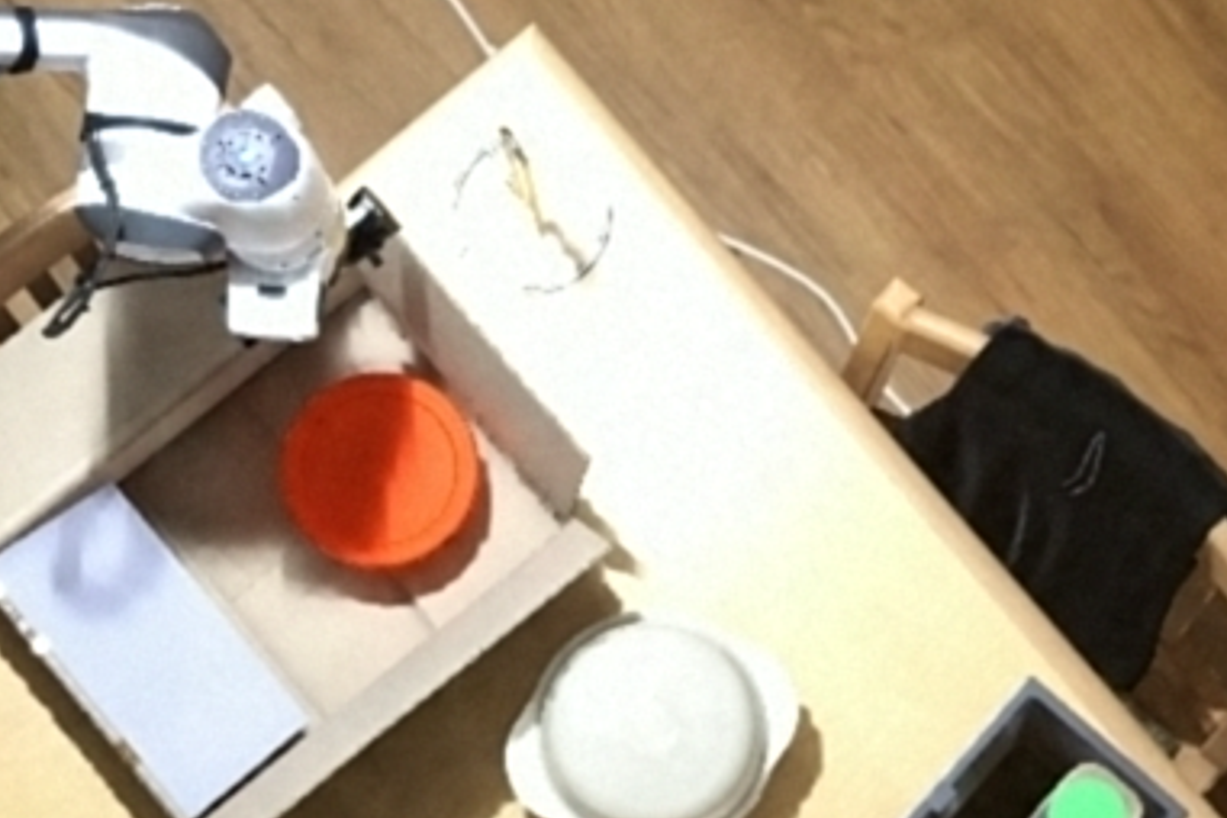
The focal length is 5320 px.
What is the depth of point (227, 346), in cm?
425.4
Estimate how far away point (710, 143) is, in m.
5.169
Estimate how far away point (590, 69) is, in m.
5.176
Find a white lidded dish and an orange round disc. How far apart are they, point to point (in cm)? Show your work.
White lidded dish: at (648, 735), depth ≈ 417.9 cm
Orange round disc: at (352, 442), depth ≈ 426.2 cm
Offset in the image plane ≈ 33.4 cm
Depth offset = 426.2 − 417.9 = 8.3 cm
Distance = √(offset in the image plane² + depth offset²) = √(33.4² + 8.3²) = 34.4 cm
